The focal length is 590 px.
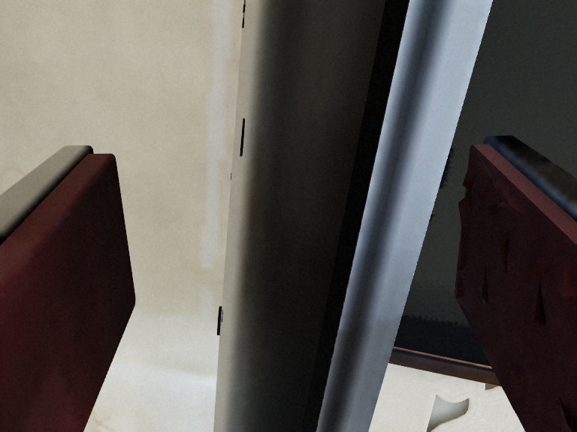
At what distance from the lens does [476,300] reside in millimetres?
69

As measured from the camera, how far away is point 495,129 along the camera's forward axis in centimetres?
27.1

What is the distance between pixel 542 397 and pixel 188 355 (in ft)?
1.172

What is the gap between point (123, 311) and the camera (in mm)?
73

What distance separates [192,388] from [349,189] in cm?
39.0

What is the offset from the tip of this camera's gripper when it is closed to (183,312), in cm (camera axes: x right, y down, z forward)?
(-6.6, 5.9, 29.4)

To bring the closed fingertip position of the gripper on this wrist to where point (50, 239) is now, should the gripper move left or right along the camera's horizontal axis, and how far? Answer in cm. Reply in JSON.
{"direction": "left", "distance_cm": 2.1}

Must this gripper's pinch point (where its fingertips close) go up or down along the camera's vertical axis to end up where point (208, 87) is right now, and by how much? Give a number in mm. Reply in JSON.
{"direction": "up", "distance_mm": 65}

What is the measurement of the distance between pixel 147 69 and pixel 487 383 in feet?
0.851

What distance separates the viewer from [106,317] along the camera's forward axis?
0.066 meters

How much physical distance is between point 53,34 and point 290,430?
285mm

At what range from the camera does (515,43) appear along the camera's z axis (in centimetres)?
25.1

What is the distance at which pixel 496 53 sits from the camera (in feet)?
0.833

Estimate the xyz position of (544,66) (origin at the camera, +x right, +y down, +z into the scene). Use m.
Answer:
(0.109, -0.064, 0.253)

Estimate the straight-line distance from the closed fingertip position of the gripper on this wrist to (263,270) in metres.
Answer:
0.026

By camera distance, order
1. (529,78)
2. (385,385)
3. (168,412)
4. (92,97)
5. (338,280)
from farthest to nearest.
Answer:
(168,412)
(385,385)
(92,97)
(529,78)
(338,280)

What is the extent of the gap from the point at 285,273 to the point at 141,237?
311 millimetres

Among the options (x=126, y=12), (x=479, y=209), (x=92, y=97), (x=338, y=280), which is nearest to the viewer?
(x=338, y=280)

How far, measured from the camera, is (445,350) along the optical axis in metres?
0.343

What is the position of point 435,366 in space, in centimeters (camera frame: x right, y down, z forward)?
(8.6, 8.9, 34.8)

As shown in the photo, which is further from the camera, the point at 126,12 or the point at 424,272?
the point at 424,272

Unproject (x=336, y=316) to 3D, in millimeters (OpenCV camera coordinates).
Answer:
(4, 8, 44)

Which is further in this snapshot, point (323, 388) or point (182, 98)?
point (182, 98)

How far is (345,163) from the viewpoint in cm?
3.9

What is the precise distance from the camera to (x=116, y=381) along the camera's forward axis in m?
0.413

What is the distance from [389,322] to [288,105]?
1.7 cm

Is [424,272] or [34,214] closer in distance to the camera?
[34,214]
